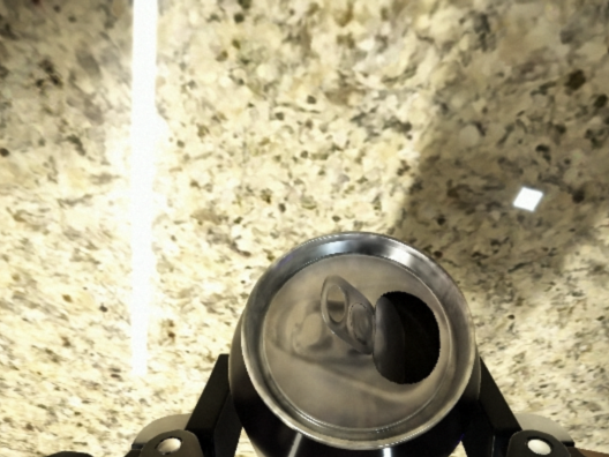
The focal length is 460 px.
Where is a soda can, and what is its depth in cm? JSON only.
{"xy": [338, 304], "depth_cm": 11.5}
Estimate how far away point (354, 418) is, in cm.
9.9
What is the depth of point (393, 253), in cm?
12.6
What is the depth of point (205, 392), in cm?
11.9
